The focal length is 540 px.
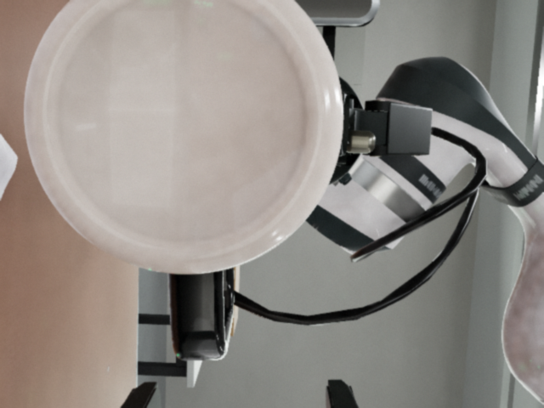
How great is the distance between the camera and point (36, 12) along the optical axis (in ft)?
2.103

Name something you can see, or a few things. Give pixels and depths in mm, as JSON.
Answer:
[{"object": "white mug", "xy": [205, 115], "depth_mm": 141}]

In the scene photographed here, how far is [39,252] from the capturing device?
67.5 centimetres

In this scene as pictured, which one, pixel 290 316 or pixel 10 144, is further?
pixel 10 144

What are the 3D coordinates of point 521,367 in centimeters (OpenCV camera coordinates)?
(22.0, 14.4, 47.8)

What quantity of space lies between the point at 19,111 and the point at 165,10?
1.762 feet

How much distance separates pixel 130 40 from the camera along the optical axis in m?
0.138

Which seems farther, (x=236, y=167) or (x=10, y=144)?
(x=10, y=144)

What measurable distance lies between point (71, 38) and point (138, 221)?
0.049m

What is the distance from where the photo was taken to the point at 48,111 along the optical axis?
13.8cm

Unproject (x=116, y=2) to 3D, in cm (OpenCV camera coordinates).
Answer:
(-3.9, -5.0, 13.5)

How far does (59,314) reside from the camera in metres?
0.749

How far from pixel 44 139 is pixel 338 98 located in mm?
77

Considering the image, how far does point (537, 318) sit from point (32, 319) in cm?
55.8

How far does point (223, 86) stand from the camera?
0.459 ft

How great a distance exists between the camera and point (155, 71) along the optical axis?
13.9 centimetres

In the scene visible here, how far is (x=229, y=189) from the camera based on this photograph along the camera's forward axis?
143mm

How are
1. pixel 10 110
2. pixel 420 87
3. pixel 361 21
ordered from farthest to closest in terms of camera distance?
1. pixel 10 110
2. pixel 420 87
3. pixel 361 21
